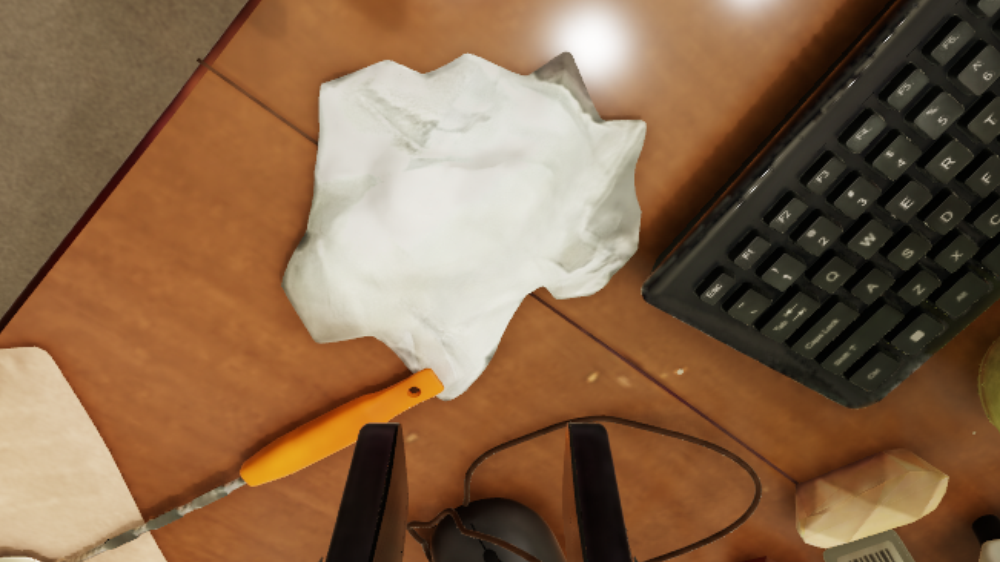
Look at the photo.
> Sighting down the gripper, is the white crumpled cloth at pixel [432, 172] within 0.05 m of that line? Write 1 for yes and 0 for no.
1
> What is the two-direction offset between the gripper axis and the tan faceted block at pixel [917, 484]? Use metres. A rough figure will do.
0.20 m right and 0.17 m down
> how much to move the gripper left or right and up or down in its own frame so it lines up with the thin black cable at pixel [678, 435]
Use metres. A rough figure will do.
0.08 m right and 0.14 m down
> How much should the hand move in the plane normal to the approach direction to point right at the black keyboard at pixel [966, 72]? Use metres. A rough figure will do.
0.16 m right and 0.03 m up
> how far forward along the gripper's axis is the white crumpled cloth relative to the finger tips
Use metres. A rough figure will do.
0.15 m
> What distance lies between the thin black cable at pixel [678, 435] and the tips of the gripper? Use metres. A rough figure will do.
0.23 m
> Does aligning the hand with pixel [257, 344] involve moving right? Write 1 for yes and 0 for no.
0
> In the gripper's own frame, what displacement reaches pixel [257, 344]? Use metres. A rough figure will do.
0.10 m left, 0.09 m down and 0.15 m forward
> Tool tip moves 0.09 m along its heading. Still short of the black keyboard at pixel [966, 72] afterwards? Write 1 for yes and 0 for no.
1
